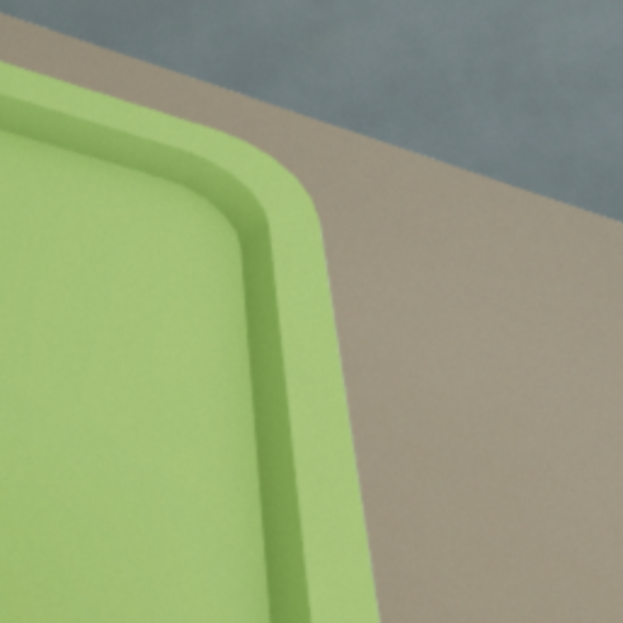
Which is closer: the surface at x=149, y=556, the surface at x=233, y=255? Pretty sure it's the surface at x=149, y=556.
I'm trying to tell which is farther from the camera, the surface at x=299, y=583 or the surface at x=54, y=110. The farther one is the surface at x=54, y=110.
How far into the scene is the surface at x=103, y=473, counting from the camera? Approximately 21.4 cm.
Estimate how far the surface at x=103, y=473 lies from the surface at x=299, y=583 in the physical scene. Close to 3.4 cm.
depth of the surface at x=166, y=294 Depth: 25.3 cm.
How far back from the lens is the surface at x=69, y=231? I'd say 25.5 cm.
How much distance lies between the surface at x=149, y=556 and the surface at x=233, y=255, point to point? I get 8.0 cm.
